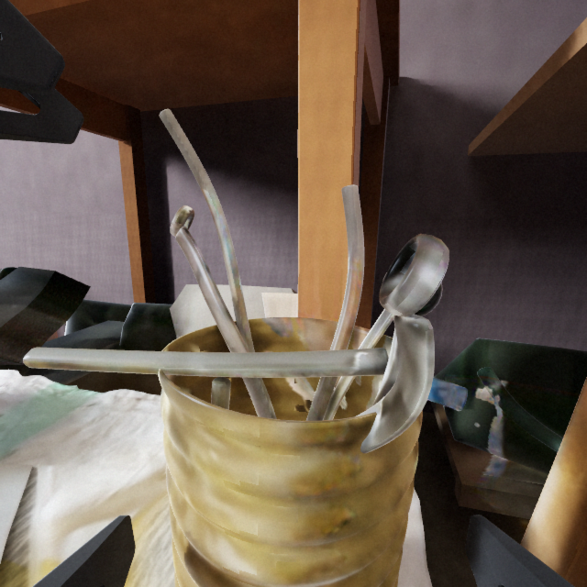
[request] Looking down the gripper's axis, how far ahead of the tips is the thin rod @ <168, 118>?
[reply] around 7.9 cm
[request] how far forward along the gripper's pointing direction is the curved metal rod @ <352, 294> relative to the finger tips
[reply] around 6.9 cm
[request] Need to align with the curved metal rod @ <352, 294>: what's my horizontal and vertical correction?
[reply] right by 2.5 cm, up by 5.4 cm
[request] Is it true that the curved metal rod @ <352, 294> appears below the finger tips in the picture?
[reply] no
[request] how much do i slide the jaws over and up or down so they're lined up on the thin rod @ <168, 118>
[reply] left by 5.6 cm, up by 13.0 cm
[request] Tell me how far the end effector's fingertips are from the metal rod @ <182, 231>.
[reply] around 13.5 cm
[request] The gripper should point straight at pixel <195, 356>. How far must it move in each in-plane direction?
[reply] left by 3.4 cm, up by 4.6 cm
